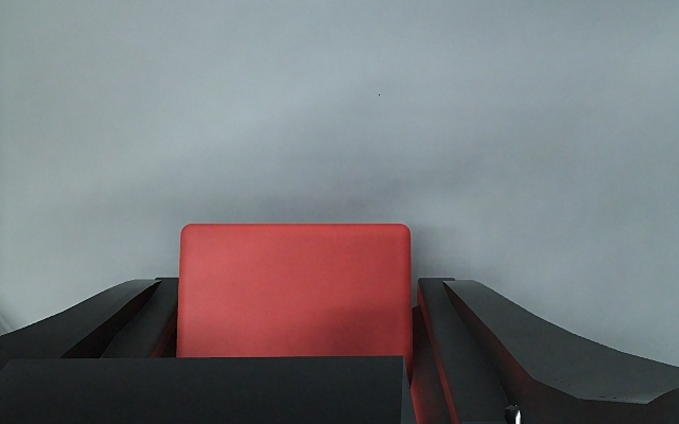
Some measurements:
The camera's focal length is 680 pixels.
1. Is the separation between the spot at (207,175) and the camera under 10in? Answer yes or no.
yes
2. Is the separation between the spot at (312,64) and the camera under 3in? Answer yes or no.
no
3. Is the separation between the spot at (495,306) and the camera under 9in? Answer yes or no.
yes
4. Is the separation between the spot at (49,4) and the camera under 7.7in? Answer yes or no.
yes
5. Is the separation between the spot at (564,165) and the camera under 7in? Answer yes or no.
yes
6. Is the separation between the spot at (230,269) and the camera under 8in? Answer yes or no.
yes
